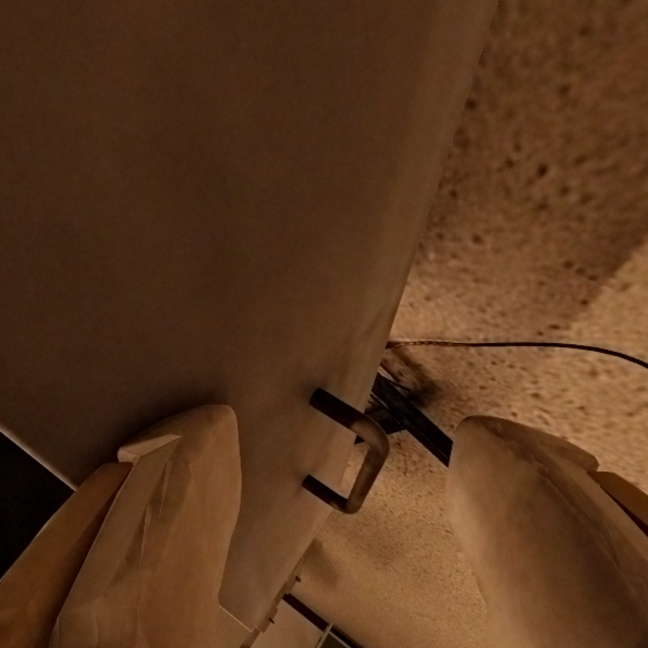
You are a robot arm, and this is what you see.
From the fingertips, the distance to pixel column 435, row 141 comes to 9.1 cm.
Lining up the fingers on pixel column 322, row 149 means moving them 0.5 cm to the left and 5.2 cm up.
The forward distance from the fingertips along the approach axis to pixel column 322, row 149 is 1.3 cm.
